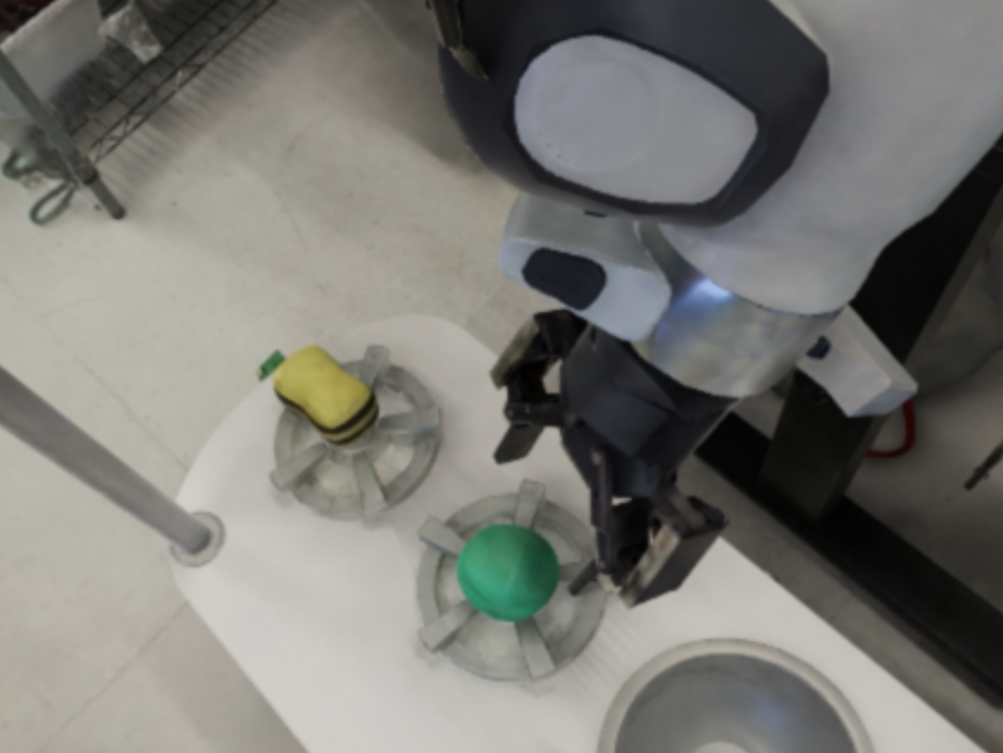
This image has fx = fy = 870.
1. Before the grasp: does the green toy near (506, 589) fit within a 4 cm grip aperture?
no
